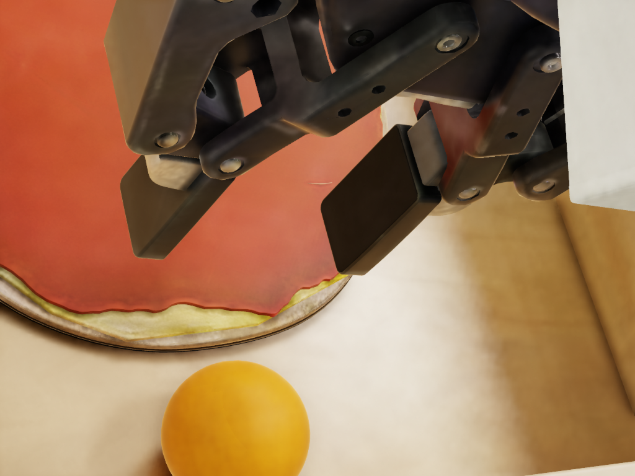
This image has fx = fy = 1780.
What's the camera's distance to the spot at x=315, y=239? I need it in centimeters. Just the number. -> 53.2
Please report the distance between the lens and the spot at x=420, y=357. I need it in centimeters. Just the number. -> 53.0
Between the spot at x=77, y=177 and the spot at x=315, y=239, what's the distance? I need it in centimeters. Just the number. -> 7.3
Give the depth of the spot at x=457, y=38 relative to the camera. I need it in centimeters. Just the number. -> 34.5
